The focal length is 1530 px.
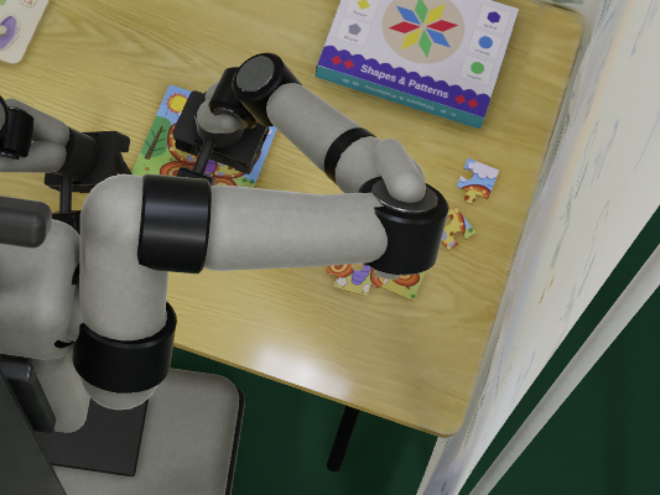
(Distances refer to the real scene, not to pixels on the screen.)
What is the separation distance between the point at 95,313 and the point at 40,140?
402mm

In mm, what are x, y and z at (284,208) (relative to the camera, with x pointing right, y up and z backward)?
(-42, 36, -1398)

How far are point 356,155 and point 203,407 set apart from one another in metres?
0.934

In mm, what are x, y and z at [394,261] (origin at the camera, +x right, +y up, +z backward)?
(61, -13, -1444)

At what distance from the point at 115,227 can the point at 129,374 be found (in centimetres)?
16.5

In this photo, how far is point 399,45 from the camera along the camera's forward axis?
195.5cm

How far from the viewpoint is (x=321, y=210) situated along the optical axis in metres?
1.410

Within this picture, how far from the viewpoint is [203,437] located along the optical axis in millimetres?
2353

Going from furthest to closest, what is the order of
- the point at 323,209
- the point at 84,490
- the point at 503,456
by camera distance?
the point at 84,490, the point at 503,456, the point at 323,209

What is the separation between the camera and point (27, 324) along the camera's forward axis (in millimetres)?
1419

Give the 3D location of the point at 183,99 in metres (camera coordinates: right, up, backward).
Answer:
(-0.186, 0.188, -1.943)

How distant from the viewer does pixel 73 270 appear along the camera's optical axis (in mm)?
1444

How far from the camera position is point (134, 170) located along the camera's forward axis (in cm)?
190.6

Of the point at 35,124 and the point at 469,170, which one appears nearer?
the point at 35,124

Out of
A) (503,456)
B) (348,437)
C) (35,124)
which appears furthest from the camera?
(348,437)

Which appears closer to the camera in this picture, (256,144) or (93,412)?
(256,144)

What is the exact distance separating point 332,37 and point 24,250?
0.657 metres

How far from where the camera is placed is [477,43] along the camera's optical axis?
1963 millimetres

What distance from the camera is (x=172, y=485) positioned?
2.325 metres

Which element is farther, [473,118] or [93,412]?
[93,412]

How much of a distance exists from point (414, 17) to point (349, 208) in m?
0.613

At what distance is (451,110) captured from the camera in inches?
76.25

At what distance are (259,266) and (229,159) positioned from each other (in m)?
0.432
